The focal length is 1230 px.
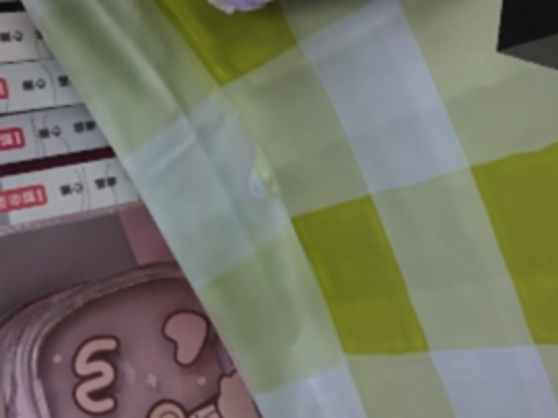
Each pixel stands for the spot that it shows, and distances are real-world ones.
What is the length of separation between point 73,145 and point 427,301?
5.09 inches

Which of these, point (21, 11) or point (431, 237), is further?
point (21, 11)

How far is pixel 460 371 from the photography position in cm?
39.5

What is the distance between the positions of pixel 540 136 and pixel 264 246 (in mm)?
141

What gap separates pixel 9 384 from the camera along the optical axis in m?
0.506

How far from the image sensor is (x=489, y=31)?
0.327m

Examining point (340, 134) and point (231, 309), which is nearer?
point (340, 134)

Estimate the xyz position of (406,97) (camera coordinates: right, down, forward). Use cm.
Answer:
(3.8, -3.3, 36.6)

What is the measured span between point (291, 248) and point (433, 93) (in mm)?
109

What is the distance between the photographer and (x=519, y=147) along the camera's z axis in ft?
1.095

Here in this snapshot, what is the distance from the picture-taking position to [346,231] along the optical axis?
42.4 cm

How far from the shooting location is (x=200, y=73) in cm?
42.9

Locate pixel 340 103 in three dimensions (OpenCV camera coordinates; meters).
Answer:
(0.020, -0.034, 0.395)

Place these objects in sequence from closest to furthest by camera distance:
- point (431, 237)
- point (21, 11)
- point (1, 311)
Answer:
point (431, 237) < point (21, 11) < point (1, 311)

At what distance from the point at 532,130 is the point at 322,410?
0.168 metres

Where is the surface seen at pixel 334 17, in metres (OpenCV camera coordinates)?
(0.017, -0.058, 0.373)

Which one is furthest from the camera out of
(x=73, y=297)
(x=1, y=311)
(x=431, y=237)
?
(x=1, y=311)

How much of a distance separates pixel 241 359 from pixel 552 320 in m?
0.147

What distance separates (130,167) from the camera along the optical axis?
41.5cm

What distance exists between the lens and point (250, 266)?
44.2 cm

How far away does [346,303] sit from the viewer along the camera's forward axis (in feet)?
1.448
